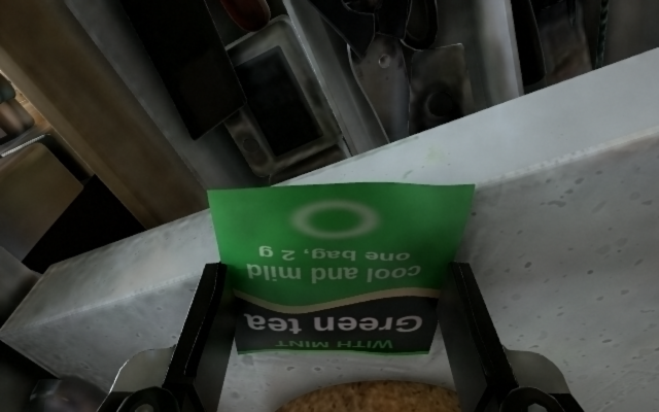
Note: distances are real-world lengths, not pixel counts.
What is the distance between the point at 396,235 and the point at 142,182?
6.00 inches

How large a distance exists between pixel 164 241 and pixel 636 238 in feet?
0.517

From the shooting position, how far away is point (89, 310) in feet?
0.465

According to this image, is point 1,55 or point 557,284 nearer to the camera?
point 557,284

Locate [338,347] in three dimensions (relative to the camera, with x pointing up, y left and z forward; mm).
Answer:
(-49, -3, 139)

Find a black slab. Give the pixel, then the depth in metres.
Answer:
(204,98), 0.223 metres

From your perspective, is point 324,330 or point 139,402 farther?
point 324,330

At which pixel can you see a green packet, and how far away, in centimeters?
[272,251], 10.8 centimeters

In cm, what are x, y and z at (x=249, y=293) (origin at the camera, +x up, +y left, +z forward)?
(-2.6, 2.4, 11.9)

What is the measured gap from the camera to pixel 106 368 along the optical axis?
6.45 inches

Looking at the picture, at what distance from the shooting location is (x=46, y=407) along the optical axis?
0.542ft

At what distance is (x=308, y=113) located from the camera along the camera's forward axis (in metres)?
0.243

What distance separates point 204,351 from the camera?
0.093 meters

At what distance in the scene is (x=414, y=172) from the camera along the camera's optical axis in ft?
0.404

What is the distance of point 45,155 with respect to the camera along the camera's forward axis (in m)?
0.208

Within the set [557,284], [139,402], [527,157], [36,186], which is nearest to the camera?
[139,402]

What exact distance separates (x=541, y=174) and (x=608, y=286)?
0.180 ft

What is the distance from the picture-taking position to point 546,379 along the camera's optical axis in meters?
0.089

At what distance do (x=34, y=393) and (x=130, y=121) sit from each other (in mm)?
131
